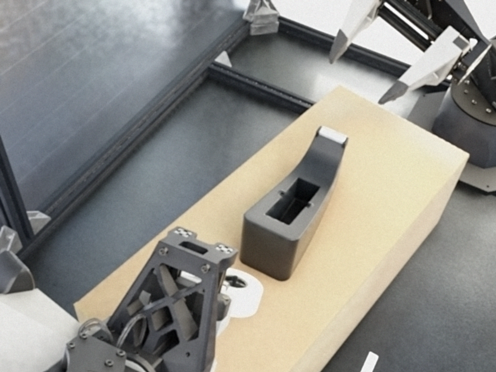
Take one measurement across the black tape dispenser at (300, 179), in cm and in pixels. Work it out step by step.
True span ~ 16.2 cm
Endpoints: (255, 270), (327, 128)
Span in the image = sqrt((327 - 255)**2 + (270 - 128)**2) = 159 px
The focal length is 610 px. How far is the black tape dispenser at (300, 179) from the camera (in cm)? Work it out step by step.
Distance from the camera = focal length * true span / span in the image = 610 * 16.2 / 159 = 62.2 cm
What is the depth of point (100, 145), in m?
0.835
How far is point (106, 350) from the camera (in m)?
0.338
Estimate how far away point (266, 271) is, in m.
0.573
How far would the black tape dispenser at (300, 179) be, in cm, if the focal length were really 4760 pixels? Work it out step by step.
Distance from the camera = focal length * true span / span in the image = 4760 * 16.2 / 159 = 485.0 cm
